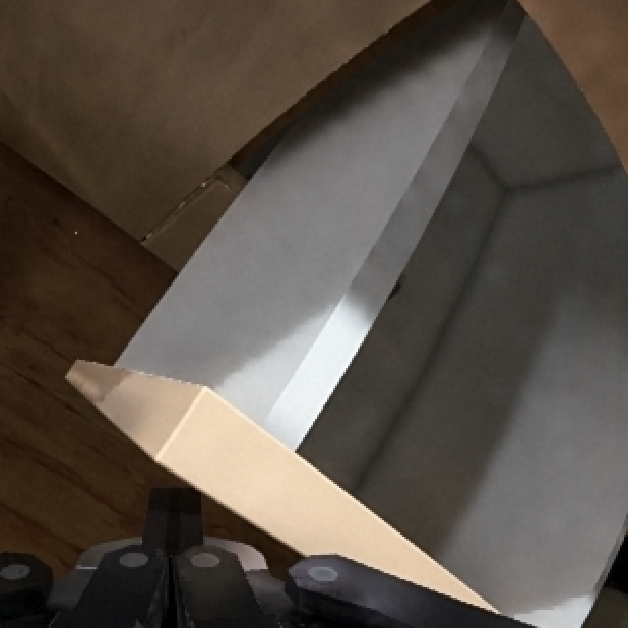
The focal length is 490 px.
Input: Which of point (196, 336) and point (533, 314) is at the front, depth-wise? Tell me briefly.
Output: Between point (196, 336) and point (533, 314), the lens is nearest to point (196, 336).
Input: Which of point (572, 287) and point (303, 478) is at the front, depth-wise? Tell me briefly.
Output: Between point (572, 287) and point (303, 478), the lens is nearest to point (303, 478).
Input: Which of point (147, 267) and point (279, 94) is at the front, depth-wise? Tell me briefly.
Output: Between point (147, 267) and point (279, 94), the lens is nearest to point (279, 94).
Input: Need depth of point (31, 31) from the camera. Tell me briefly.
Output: The z-distance from the camera to point (31, 31) is 32 cm.
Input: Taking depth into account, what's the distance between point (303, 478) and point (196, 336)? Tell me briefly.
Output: A straight line from point (303, 478) to point (196, 336) would be 12 cm long.
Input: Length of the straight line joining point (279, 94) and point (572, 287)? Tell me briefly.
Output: Going straight from point (279, 94) to point (572, 287) covers 29 cm.
